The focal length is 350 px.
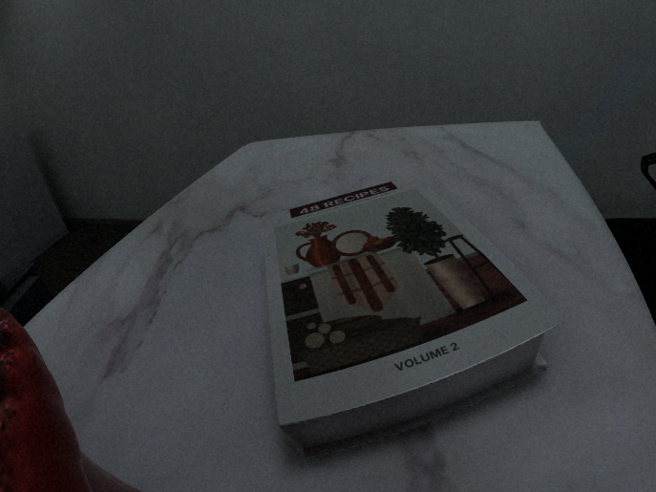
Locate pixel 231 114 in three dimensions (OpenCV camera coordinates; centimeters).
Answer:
(-46.7, -63.7, 157.8)

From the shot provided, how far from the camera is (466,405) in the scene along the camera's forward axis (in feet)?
0.575

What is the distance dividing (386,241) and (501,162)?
0.269m

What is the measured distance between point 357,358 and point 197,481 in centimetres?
11.9

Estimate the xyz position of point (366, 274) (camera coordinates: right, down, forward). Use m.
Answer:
(0.025, 0.019, 0.226)

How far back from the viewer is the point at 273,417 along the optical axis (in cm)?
19.7

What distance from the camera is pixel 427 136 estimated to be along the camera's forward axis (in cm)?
55.2

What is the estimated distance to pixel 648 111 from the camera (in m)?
0.900

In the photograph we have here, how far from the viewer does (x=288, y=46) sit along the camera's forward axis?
50.70 inches

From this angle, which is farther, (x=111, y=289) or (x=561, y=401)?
(x=111, y=289)

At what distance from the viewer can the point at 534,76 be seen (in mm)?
1036

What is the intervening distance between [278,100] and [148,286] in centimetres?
131.2

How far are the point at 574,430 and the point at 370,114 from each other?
1.377 meters

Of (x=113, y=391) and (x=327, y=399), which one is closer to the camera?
(x=327, y=399)

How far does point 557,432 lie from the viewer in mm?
144

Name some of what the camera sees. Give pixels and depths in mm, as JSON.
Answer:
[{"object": "white box", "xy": [414, 337], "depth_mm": 175}]

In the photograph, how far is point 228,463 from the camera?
17.2 centimetres
